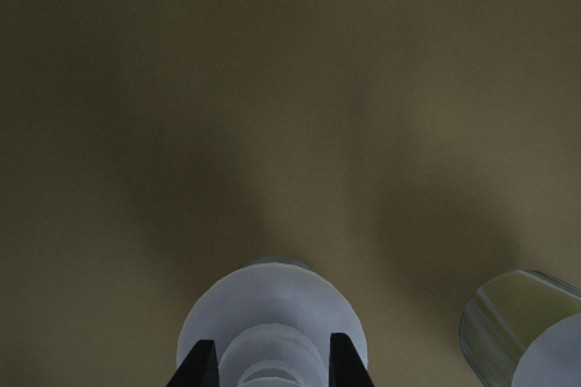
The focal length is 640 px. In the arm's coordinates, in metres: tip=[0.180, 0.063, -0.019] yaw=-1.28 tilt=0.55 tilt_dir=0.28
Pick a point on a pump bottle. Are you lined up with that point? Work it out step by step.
Pump bottle: pixel (575, 348)
Where the gripper would land: (279, 307)
Error right in the image ≈ 0.081 m
Error up in the image ≈ -0.015 m
Image right, in the arm's axes = (cos(yaw), sin(yaw)) = (cos(-1.28), sin(-1.28)) = (0.287, -0.958)
Image up, in the arm's axes = (-sin(yaw), cos(yaw)) = (0.958, 0.287)
Move = error right * image right + error up * image up = 0.081 * (0.287, -0.958) + (-0.015) * (0.958, 0.287) = (0.009, -0.082) m
New position = tip + move = (0.180, 0.063) + (0.009, -0.082) = (0.189, -0.019) m
Distance to move = sqrt(0.009^2 + (-0.082)^2) = 0.082 m
Lined up (within 0.02 m)? 0.082 >= 0.02, so no
